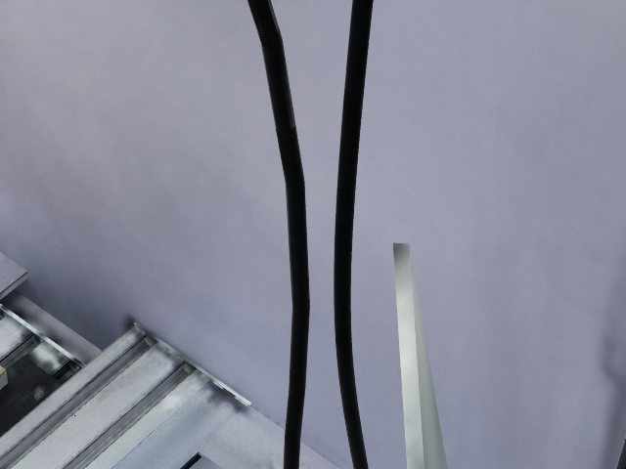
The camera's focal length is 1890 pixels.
> dist the spot at pixel (571, 239) to the spot at pixel (283, 418) in centimetres? Roughly is fine. Reply in plain English.
The real-world distance between the spot at pixel (571, 239) and the spot at pixel (283, 418) is approximately 30 cm.
> Where along the depth axis is the spot at pixel (283, 418), counting from the camera in centimetres? Roughly is fine. Reply in plain English.
Relative to the camera, the spot at pixel (283, 418) sits at a depth of 106 cm.
> Can you tell how far the spot at pixel (239, 58) is from the camera in centimetres? Roughly is fine. Reply in plain English.
The distance between the camera and the spot at pixel (239, 58) comes out to 89 cm.
> For this image, is the spot at pixel (325, 291) less than 70 cm away from the camera? Answer yes or no.
no
> Roughly how far is the spot at pixel (239, 58) from the spot at pixel (231, 447) in the actual scene in centimetres? Roughly is fine. Reply in plain English.
Measured in 3D, the distance from the spot at pixel (239, 58) to the spot at pixel (231, 447) is 26 cm.
